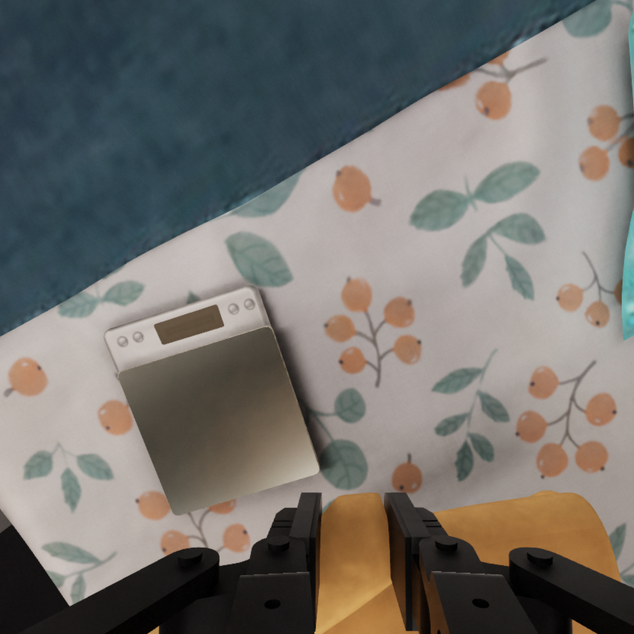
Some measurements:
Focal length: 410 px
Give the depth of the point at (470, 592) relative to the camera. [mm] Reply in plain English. 62 mm from the camera.
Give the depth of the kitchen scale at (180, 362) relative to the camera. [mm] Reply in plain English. 245 mm from the camera.
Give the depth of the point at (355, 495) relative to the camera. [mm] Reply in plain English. 127 mm from the camera.
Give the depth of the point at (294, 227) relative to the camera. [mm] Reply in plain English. 252 mm from the camera.
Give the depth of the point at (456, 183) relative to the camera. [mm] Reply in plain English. 247 mm from the camera.
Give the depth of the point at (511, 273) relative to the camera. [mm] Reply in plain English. 250 mm from the camera.
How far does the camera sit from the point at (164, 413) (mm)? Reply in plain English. Roughly 248 mm from the viewpoint.
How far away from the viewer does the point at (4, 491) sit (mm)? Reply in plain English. The point at (4, 491) sits about 274 mm away.
